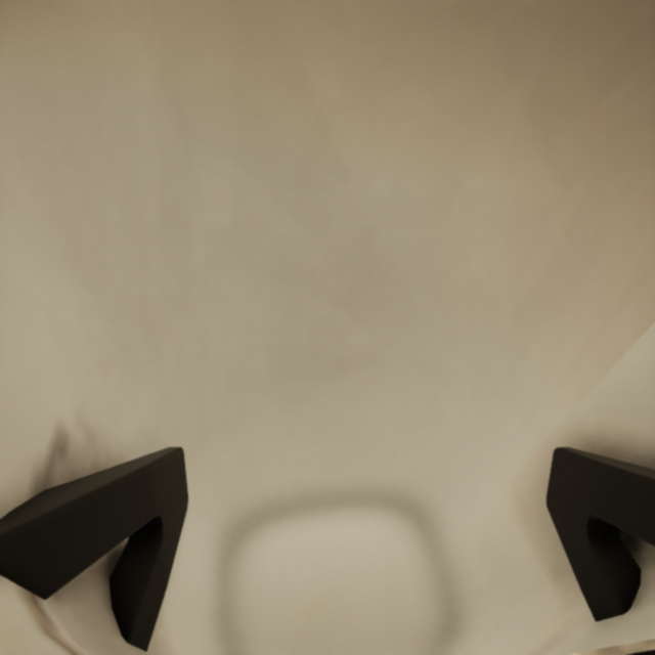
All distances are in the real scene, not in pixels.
From the point at column 515, row 262 to the point at column 80, row 287 it is 3.2 inches.
From the point at column 127, row 421 to the point at column 640, row 135 it is 4.0 inches.
From the point at column 586, row 326 to the point at column 251, row 112 it is 2.9 inches.
Seen from the camera, the point at column 265, row 280 lies at a depth of 3.7 inches.
